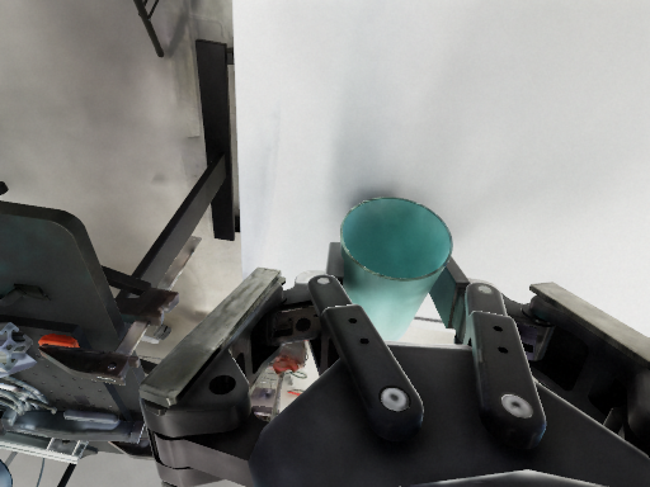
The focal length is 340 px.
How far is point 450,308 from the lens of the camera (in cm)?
13.8

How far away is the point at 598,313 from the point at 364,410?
83mm

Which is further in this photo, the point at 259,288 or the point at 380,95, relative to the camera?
the point at 380,95

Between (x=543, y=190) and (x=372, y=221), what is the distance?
0.266ft

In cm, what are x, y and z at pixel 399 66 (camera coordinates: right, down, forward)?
(2.8, -6.7, 13.1)

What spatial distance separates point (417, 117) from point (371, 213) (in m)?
0.047

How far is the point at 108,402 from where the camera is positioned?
0.493 meters

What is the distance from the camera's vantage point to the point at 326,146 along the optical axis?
154 mm

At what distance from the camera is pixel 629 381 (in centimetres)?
9.0

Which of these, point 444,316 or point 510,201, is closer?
point 444,316

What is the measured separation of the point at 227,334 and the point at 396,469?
0.050 m

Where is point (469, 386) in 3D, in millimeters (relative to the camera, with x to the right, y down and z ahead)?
(36, 35, 85)

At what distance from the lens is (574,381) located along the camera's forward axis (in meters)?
0.114

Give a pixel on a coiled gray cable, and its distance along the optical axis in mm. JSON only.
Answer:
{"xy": [8, 392], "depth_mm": 444}

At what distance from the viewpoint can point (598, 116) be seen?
0.138 meters

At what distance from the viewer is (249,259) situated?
20.4 centimetres

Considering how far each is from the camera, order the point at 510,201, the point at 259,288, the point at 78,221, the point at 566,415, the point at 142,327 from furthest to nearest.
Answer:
the point at 142,327 > the point at 78,221 > the point at 510,201 > the point at 259,288 > the point at 566,415

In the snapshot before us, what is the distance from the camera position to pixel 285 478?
0.063 meters
